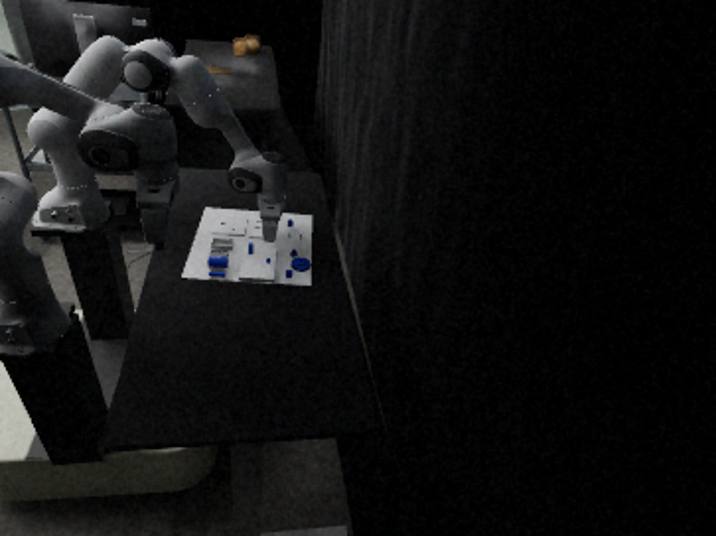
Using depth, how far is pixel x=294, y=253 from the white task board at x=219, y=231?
0.27 m

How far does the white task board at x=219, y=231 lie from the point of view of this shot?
1.58 m

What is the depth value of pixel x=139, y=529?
1.60 m

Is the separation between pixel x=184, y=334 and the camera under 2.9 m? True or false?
True

